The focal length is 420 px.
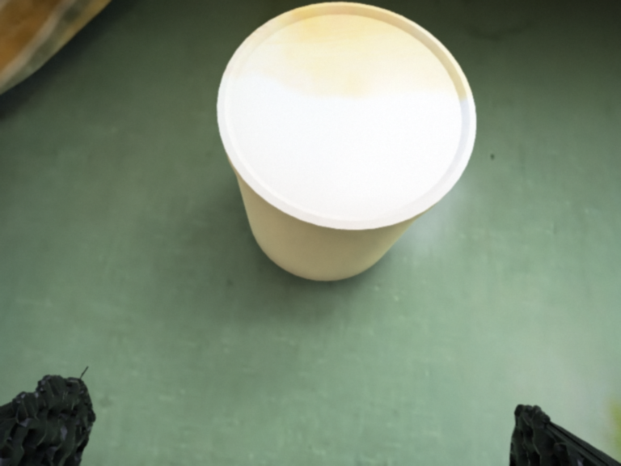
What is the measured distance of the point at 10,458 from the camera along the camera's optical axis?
0.07 meters

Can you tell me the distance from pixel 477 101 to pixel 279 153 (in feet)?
0.56

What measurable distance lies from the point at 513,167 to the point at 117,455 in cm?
25.0

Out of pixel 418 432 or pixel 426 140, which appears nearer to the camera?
pixel 426 140

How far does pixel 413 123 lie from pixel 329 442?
147 mm

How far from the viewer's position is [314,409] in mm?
198

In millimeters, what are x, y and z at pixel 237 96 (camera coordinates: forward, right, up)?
(137, -24, 45)

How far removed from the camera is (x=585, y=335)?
0.21 m

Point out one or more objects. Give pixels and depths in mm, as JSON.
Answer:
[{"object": "cream tub", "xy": [320, 125], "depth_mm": 136}]

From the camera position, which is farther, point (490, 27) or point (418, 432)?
point (490, 27)

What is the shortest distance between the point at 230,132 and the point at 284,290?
103 millimetres

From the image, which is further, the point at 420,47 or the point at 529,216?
the point at 529,216

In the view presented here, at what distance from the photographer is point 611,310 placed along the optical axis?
8.66 inches

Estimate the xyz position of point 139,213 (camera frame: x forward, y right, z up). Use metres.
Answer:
(0.221, -0.090, 0.010)

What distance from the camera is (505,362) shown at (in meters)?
0.21

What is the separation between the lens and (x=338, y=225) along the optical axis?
0.12 m

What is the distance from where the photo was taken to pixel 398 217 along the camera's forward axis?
0.13m

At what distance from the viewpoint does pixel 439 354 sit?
0.685 feet
